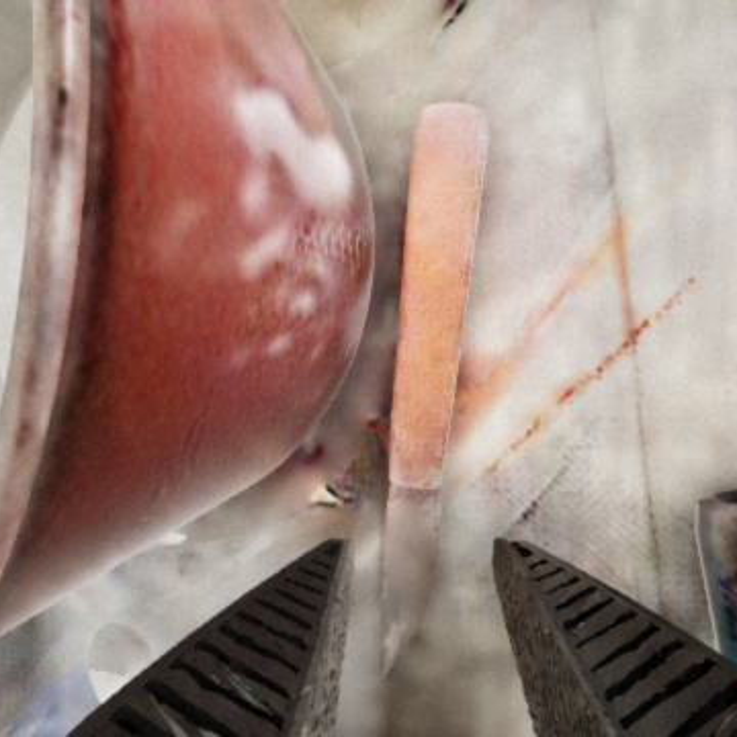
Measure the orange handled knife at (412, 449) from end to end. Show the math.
Real span: about 17.5 cm
Endpoints: (385, 675), (455, 102)
Span in the image = sqrt((455 - 385)^2 + (675 - 102)^2) = 577 px
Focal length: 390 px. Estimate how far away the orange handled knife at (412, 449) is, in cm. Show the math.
Distance = focal length * real span / span in the image = 390 * 17.5 / 577 = 11.8 cm
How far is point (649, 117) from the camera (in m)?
0.101
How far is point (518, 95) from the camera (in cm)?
11.1
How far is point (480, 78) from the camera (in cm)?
11.4
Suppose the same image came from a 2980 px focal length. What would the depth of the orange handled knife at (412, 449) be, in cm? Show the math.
Distance = focal length * real span / span in the image = 2980 * 17.5 / 577 = 90.4 cm
